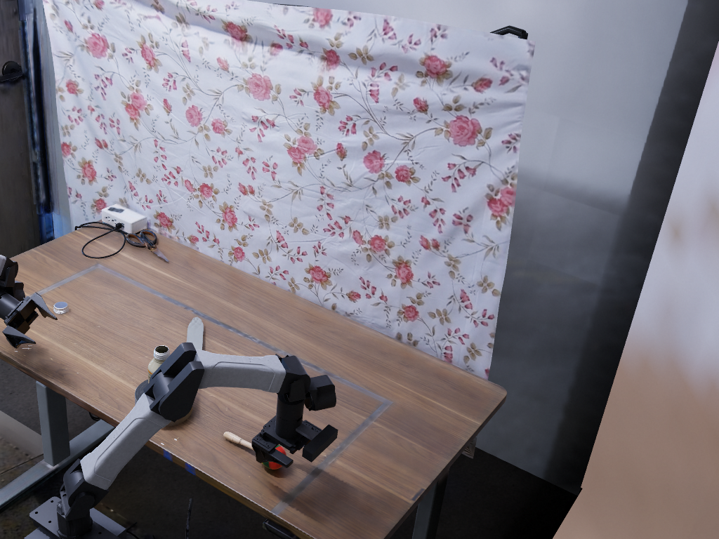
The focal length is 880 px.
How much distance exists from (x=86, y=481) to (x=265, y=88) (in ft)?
3.884

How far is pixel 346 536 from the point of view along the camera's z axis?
183.9 centimetres

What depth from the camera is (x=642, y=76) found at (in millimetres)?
2546

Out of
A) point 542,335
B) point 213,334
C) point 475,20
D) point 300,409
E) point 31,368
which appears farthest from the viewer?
point 542,335

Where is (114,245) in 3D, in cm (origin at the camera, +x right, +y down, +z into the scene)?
(-77.8, -7.5, 278.0)

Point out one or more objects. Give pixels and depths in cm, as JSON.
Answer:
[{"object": "scissors", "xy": [149, 244], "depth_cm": 279.1}, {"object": "white power box", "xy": [135, 222], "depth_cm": 283.7}]

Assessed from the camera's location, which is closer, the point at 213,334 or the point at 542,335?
the point at 213,334

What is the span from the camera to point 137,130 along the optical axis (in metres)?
2.726

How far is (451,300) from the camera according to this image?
237.7 cm

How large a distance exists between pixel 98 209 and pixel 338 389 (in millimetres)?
1222

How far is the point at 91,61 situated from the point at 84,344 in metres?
0.940

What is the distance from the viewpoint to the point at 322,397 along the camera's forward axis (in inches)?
72.46

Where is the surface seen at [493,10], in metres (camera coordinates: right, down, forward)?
(0.415, -0.803, 2.714)

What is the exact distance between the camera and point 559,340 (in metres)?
3.042

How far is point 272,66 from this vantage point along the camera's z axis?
236.4 centimetres

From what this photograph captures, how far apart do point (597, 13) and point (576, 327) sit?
3.413 feet

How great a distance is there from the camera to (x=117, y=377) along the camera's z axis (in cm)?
221.7

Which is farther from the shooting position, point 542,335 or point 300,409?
point 542,335
